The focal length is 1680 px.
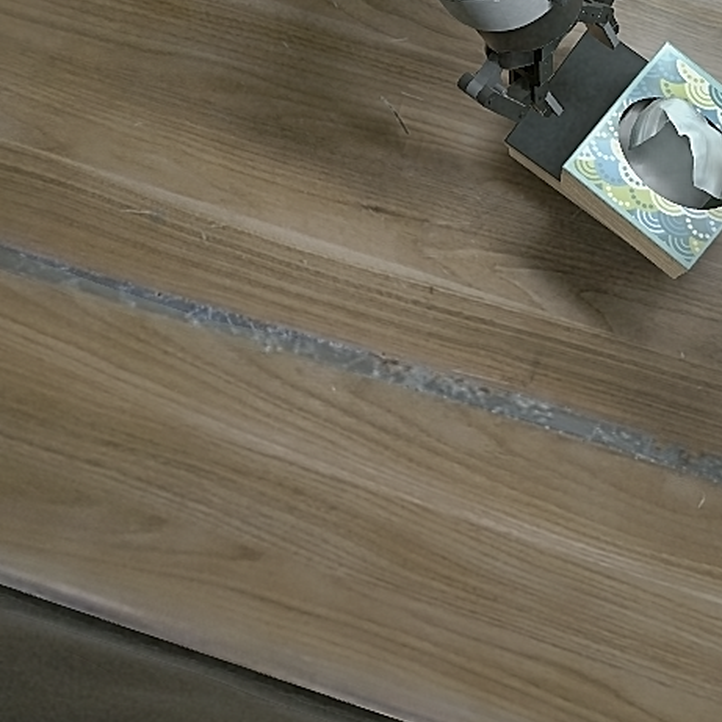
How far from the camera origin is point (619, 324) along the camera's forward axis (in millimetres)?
1333

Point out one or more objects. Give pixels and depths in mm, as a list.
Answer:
- white tissue [707, 169]: 1095 mm
- tissue box [641, 191]: 1124 mm

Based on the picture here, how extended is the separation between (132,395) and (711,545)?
0.48m

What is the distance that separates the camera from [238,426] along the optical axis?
136.7 cm

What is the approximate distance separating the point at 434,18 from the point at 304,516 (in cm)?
41.6

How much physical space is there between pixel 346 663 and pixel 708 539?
1.000 ft

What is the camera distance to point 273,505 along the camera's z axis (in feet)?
4.47

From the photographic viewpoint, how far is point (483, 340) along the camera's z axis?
4.414 feet

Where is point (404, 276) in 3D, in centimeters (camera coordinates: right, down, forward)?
(3.5, -6.8, 135.3)

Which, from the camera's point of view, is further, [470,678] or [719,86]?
[470,678]

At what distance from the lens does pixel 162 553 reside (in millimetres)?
1373

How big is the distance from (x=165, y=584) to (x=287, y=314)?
0.790 feet

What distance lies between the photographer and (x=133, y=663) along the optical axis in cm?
127.6

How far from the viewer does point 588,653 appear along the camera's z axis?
4.374 feet

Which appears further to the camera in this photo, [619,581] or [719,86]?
[619,581]

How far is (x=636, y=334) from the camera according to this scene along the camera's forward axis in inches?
52.43

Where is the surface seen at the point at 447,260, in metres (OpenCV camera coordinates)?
(0.069, -0.081, 1.349)
